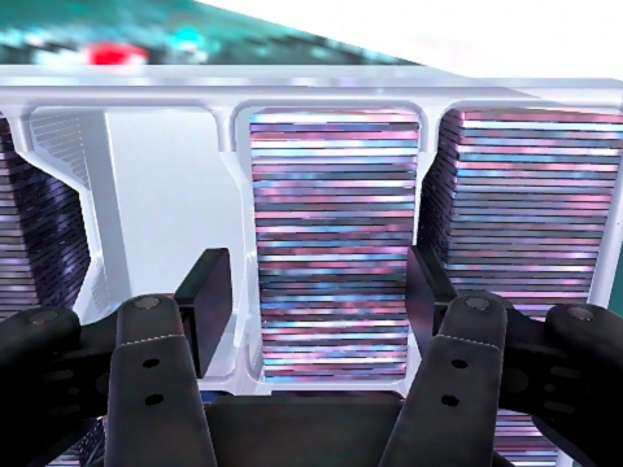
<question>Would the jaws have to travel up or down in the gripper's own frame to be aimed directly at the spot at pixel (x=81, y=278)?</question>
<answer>down</answer>
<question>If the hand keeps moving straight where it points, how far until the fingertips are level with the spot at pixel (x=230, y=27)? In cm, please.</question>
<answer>~4.4 centimetres</answer>
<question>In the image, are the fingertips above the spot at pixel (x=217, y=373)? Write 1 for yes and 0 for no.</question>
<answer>1</answer>
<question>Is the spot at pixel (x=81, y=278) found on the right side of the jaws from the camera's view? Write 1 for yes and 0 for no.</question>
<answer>0</answer>
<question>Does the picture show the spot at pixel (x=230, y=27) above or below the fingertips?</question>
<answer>above</answer>
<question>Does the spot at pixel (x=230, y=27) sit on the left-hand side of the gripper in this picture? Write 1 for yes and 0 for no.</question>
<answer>1</answer>
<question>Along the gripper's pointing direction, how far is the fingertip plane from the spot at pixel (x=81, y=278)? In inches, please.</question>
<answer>~0.9 inches</answer>
